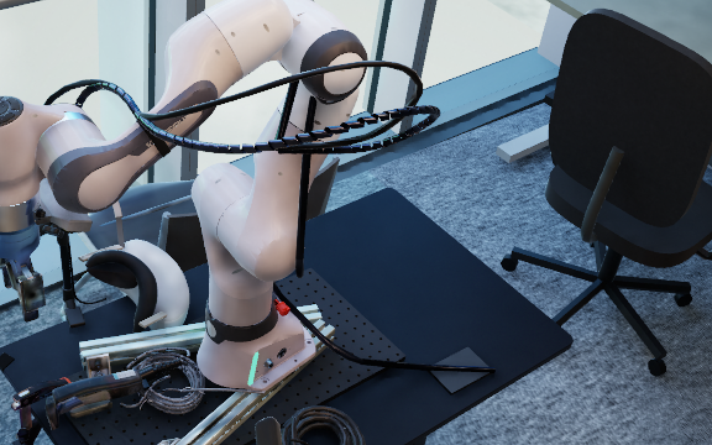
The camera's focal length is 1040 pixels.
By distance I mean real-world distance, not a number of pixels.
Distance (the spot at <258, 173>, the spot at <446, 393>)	2 feet.
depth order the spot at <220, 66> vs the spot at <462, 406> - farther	The spot at <462, 406>.
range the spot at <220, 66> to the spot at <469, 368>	3 feet.
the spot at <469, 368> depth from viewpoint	7 feet.
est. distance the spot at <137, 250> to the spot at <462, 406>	2 feet.
